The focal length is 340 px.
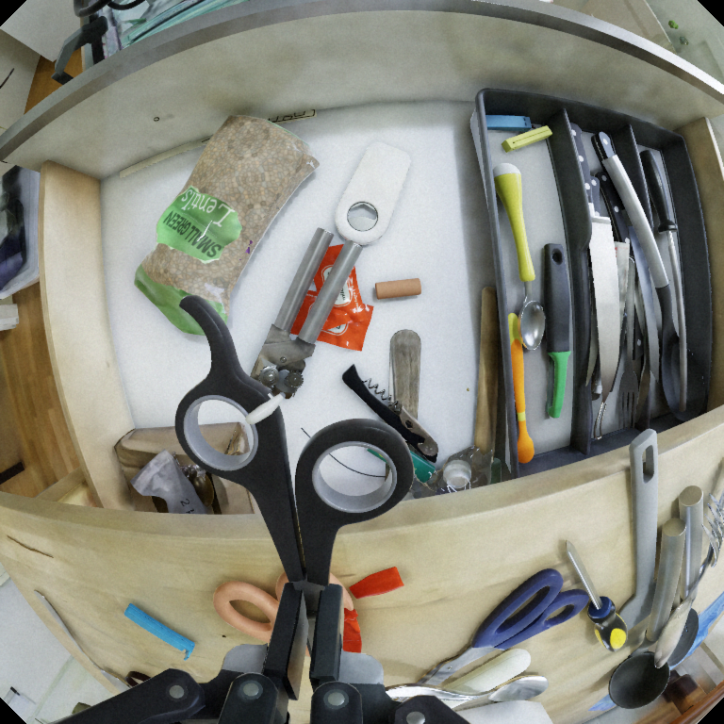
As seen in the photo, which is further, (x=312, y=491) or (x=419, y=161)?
(x=419, y=161)

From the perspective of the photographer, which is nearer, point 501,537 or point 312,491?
point 312,491

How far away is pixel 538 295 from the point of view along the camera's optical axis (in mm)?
311

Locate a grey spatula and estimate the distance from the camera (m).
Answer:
[644, 599], 0.172 m

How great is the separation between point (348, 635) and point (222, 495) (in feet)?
0.626

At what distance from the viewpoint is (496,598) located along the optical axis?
0.542 ft

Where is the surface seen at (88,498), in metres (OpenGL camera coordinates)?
(-0.295, -0.147, -0.262)

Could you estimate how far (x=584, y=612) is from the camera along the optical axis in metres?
0.176

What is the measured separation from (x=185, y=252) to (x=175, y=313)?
0.067m

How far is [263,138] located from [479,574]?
1.176ft

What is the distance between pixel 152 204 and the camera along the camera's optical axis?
0.966ft

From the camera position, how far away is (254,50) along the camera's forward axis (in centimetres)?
17.0

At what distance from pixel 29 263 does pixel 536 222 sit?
1.533m

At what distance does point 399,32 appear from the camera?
0.559ft

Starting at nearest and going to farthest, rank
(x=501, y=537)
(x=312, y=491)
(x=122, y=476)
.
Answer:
(x=312, y=491) → (x=501, y=537) → (x=122, y=476)

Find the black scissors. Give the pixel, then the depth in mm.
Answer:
(307, 568), 86 mm

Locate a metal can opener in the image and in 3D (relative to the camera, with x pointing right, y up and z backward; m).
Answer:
(282, 366), at (-0.076, -0.004, -0.317)

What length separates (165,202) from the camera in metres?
0.295

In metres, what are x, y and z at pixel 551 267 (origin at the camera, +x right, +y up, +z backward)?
(0.188, 0.094, -0.292)

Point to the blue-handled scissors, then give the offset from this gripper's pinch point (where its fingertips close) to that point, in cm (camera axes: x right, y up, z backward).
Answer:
(538, 611), offset (13.2, -8.2, -6.3)

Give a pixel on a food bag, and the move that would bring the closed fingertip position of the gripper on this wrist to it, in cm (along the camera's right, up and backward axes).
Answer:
(224,179), offset (-9.9, 23.5, -14.5)

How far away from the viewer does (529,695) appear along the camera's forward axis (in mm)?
189
